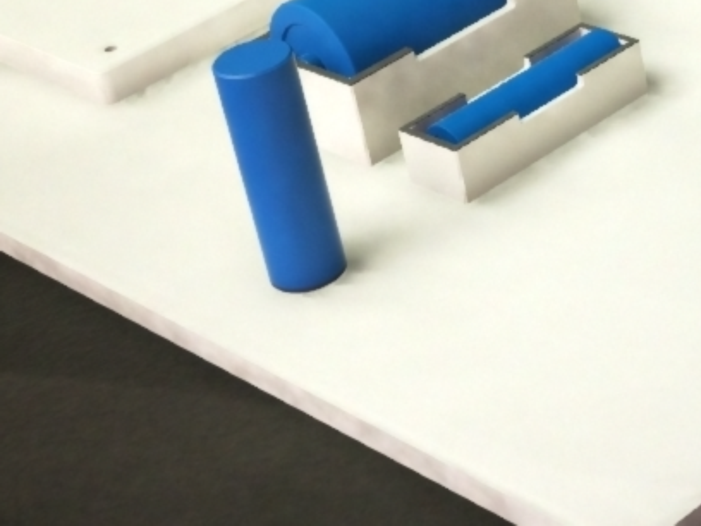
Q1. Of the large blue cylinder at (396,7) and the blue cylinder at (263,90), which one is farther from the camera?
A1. the large blue cylinder

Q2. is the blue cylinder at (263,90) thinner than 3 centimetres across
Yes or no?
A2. yes

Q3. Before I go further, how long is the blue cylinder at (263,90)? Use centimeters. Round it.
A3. roughly 5 centimetres

